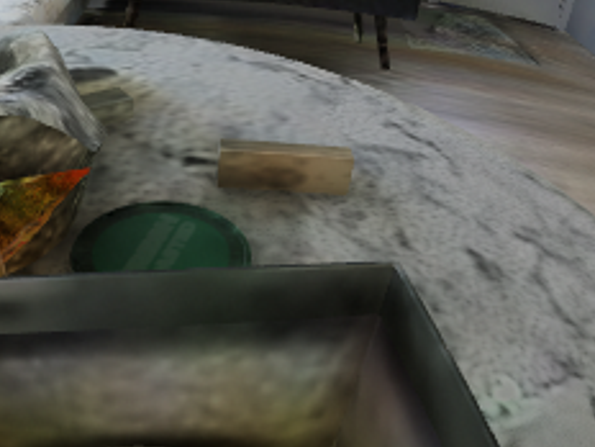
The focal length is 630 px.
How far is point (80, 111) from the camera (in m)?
0.33
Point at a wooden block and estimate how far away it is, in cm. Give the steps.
Pixel: (296, 160)
Edge pixels: (218, 162), (351, 171)
Apparent size = sqrt((351 - 218)^2 + (171 - 162)^2) = 133 px
Physical size: about 7.6 cm
Distance = focal length * physical size / apparent size = 630 * 7.6 / 133 = 36.0 cm
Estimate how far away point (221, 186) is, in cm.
35.2
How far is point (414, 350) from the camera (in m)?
0.12
